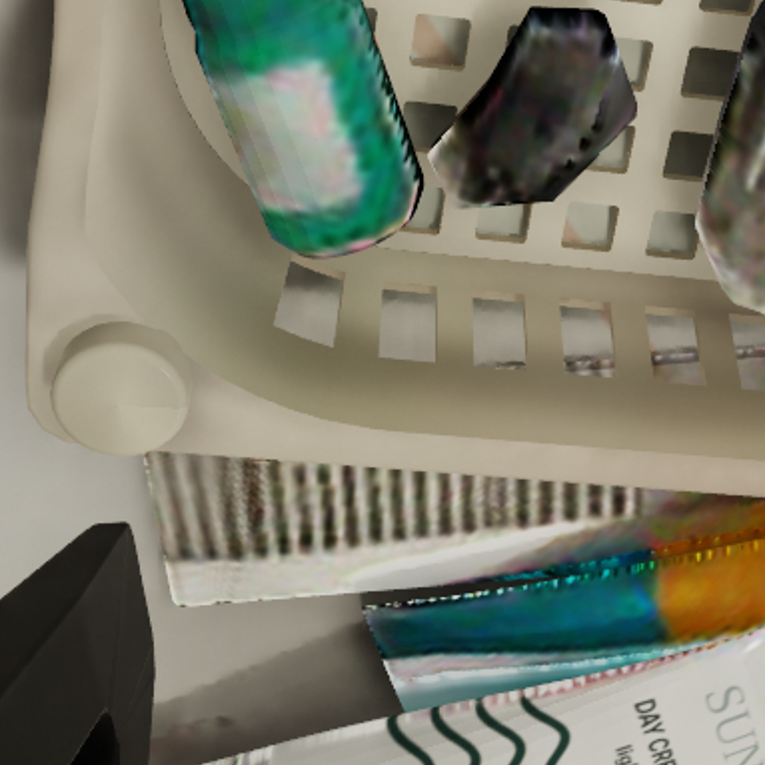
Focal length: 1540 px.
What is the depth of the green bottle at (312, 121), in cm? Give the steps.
Real span ≈ 3.5 cm
Edges: (279, 26), (359, 251)
Span in pixels = √((359 − 279)² + (251 − 26)²) = 239 px
Depth = focal length × real span / span in pixels = 1540 × 3.5 / 239 = 22.6 cm
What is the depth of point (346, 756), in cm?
27.1
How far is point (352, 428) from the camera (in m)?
0.22
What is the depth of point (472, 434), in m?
0.23
